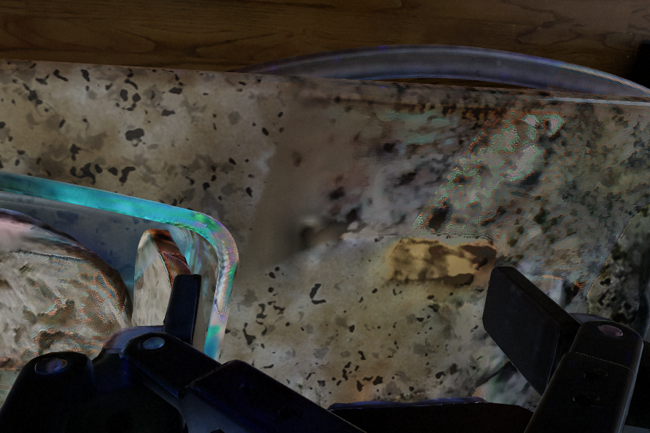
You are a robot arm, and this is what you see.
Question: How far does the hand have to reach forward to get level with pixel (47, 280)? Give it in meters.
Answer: 0.110 meters forward.

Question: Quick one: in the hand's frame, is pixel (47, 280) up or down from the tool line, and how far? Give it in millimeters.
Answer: Move 47 millimeters down.

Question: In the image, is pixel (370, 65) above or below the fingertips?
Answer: Pixel (370, 65) appears above the fingertips in the image.

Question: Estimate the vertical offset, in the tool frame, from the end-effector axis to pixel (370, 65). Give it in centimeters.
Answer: Shift 5.5 centimeters up.

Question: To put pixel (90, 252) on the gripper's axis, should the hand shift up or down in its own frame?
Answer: Shift down.

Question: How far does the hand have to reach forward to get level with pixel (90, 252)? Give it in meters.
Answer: 0.120 meters forward.

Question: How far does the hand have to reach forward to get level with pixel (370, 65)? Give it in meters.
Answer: 0.260 meters forward.

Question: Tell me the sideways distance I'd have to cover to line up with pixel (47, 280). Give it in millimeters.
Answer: My estimate is 138 millimeters left.

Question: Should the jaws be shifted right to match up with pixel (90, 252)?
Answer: No

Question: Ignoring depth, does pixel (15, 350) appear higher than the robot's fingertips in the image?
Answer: No.

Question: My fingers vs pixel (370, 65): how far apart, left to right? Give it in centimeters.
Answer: For pixel (370, 65): 6.5 centimeters right.

